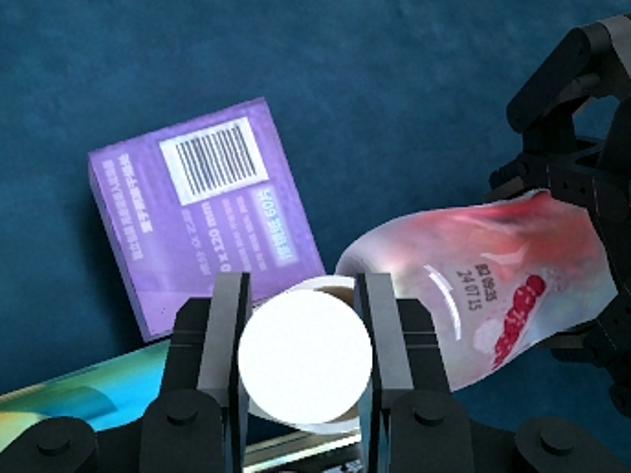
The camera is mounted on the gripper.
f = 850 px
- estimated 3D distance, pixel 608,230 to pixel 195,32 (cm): 18.5
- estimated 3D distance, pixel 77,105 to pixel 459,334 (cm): 17.5
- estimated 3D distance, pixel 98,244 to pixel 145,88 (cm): 6.8
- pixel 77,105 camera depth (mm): 341
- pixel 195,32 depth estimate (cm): 35.7
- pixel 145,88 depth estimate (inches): 13.7
